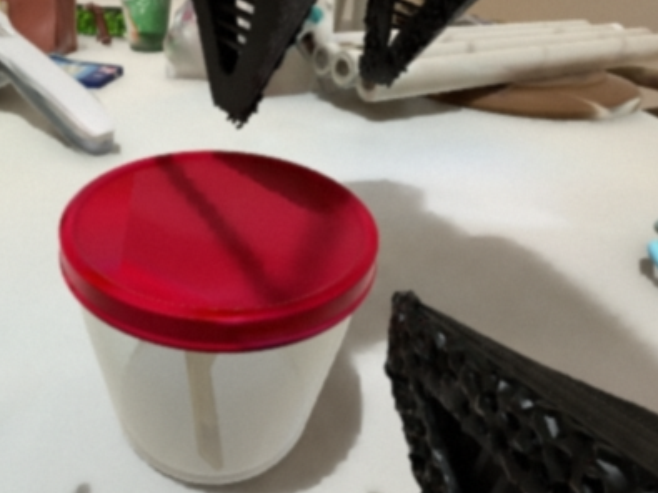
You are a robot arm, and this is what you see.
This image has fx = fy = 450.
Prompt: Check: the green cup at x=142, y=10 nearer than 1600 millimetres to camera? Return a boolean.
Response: True

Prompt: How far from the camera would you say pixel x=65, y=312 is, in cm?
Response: 20.2 centimetres.

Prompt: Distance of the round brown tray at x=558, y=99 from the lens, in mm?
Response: 598 millimetres.

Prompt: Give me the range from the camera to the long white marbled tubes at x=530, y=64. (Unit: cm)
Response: 60.7 centimetres.

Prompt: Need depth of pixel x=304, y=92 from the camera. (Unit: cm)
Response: 57.3 centimetres.

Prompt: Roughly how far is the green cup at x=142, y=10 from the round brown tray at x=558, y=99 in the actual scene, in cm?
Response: 56.9 centimetres.

